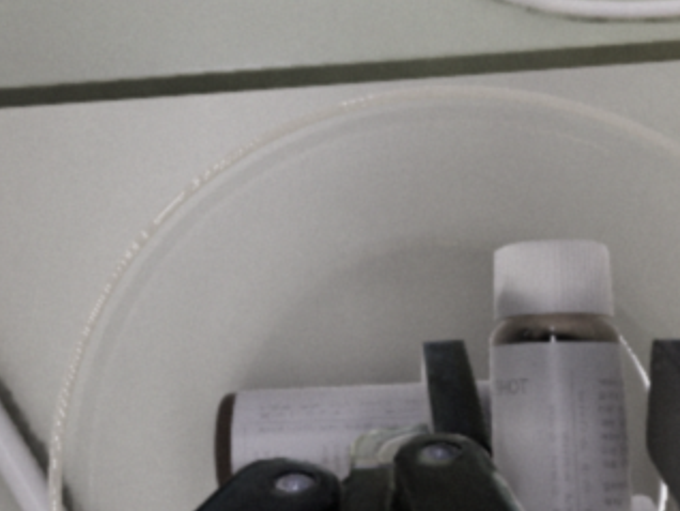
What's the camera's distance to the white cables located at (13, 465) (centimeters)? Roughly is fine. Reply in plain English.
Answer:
21 centimeters from the camera.
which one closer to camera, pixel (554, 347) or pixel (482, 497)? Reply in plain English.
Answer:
The closer one is pixel (482, 497).
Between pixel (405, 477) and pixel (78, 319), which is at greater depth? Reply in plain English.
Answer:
Pixel (78, 319), it's more distant.
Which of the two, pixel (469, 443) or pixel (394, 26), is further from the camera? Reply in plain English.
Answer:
That's pixel (394, 26).
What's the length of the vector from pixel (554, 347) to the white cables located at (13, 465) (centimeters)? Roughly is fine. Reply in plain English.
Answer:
12 centimeters or so.
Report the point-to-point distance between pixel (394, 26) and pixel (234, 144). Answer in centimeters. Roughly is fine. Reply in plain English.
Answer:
About 5 centimeters apart.
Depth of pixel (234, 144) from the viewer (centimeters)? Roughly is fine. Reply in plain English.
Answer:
Looks like 23 centimeters.
